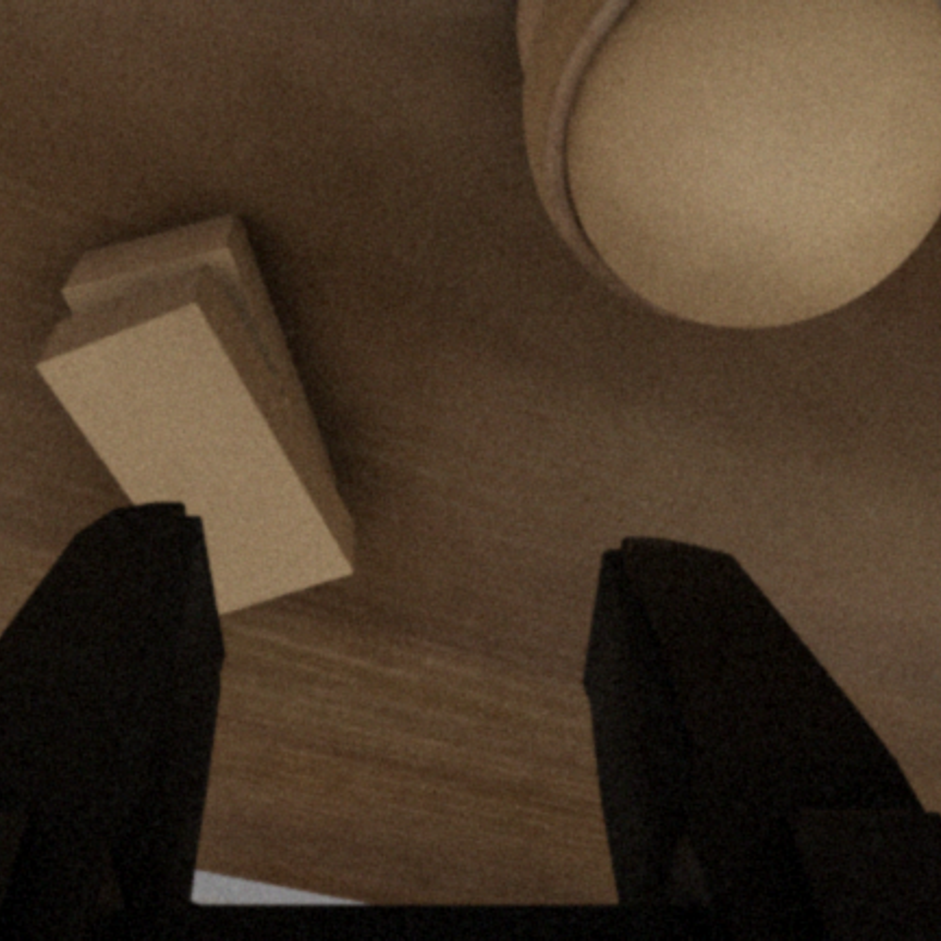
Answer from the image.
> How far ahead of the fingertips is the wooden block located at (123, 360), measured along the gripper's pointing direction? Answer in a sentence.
The along-axis distance from the fingertips to the wooden block located at (123, 360) works out to 6.3 centimeters.
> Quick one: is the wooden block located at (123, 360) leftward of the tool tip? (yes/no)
yes
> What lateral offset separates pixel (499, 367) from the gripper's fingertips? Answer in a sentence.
The lateral shift required before the jaws line up with pixel (499, 367) is 2.0 centimeters to the right.
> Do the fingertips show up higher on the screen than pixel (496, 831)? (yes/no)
Yes.
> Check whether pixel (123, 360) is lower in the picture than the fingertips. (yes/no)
No.
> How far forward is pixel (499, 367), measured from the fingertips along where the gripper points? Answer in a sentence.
Depth-wise, along the approach, pixel (499, 367) lies in front of the fingers by 9.3 centimeters.
